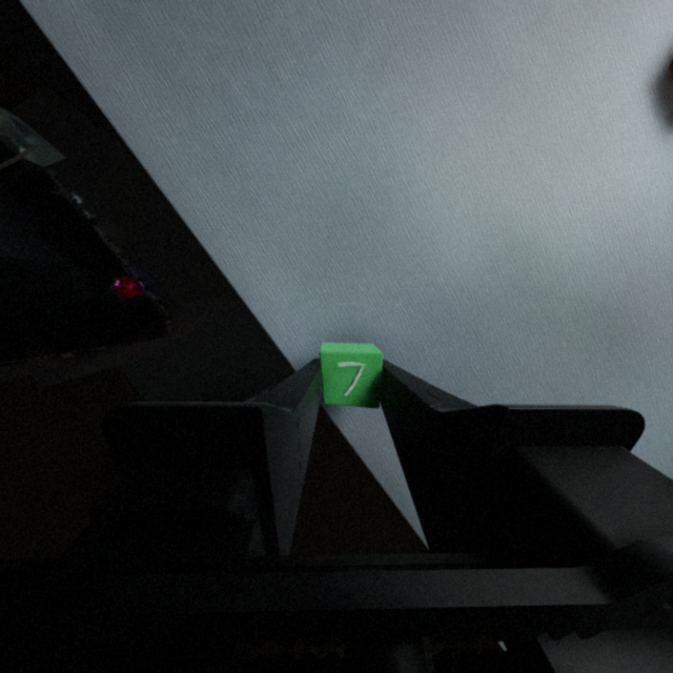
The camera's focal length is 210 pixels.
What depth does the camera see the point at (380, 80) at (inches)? 4.4 inches
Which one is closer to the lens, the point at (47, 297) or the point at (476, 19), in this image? the point at (476, 19)
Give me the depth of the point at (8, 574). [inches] 1.3 inches
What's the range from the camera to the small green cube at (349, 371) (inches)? 3.8 inches
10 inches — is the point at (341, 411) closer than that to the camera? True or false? true
